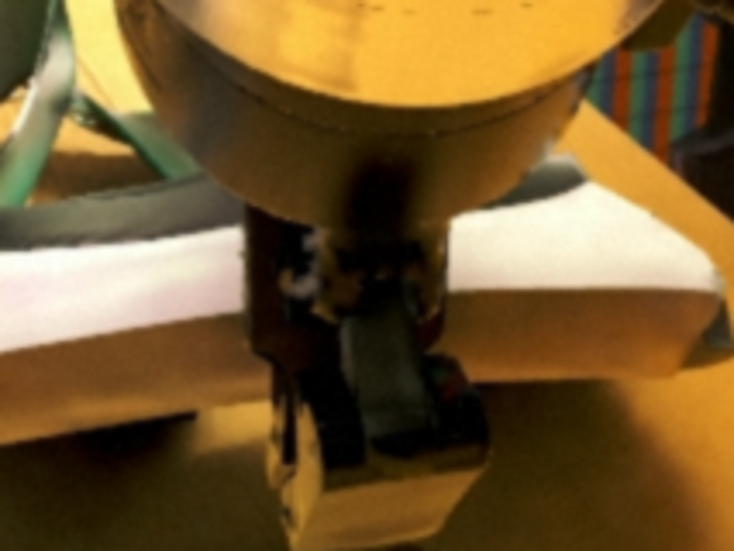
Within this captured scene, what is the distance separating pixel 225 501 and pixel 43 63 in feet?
0.438

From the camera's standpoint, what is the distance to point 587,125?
0.632 meters

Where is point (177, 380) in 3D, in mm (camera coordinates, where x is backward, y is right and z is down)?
(-384, -36, 20)

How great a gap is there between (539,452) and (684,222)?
128 mm

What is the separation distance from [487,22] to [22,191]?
30.5 centimetres

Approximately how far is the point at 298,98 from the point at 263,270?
0.263ft

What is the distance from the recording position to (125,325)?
0.366 meters

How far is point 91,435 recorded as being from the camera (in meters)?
0.479

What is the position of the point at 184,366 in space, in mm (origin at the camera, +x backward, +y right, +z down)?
(-379, -34, 17)

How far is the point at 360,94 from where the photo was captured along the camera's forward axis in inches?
9.93

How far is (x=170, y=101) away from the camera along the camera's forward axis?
0.971ft

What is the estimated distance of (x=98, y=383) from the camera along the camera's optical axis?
1.247 feet

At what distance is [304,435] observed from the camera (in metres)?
0.324

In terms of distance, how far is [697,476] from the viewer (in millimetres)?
465

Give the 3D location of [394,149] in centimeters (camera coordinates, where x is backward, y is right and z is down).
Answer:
(-27.7, 0.4, -1.7)

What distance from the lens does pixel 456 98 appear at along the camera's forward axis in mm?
253
